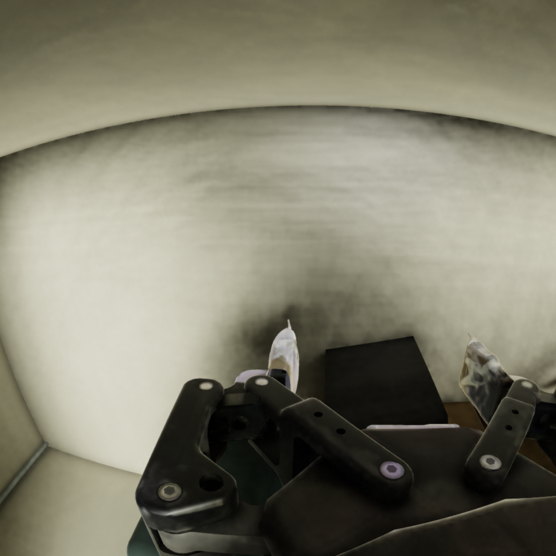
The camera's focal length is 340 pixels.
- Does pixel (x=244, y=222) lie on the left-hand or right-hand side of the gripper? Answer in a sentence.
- For alignment with pixel (x=244, y=222), the direction of travel is left.
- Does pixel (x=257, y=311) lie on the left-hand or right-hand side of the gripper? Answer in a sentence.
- For alignment with pixel (x=257, y=311), the direction of travel is left.
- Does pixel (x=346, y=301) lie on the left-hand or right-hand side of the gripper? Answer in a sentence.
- For alignment with pixel (x=346, y=301), the direction of travel is left.
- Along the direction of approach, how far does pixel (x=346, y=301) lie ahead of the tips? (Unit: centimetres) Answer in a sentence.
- The remaining forward travel before the fingers are even with pixel (x=346, y=301) is 2.8 cm.
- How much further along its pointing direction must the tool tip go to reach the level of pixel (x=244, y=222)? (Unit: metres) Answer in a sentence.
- The axial distance from the jaws to pixel (x=244, y=222) is 0.025 m.
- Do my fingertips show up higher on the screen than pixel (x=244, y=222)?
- No.
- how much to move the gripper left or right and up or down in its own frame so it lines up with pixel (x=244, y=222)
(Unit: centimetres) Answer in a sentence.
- It's 7.6 cm left and 5.4 cm up in the gripper's frame.
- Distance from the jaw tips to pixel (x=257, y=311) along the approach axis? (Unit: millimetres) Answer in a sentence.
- The along-axis distance from the fingertips to pixel (x=257, y=311) works out to 29 mm.
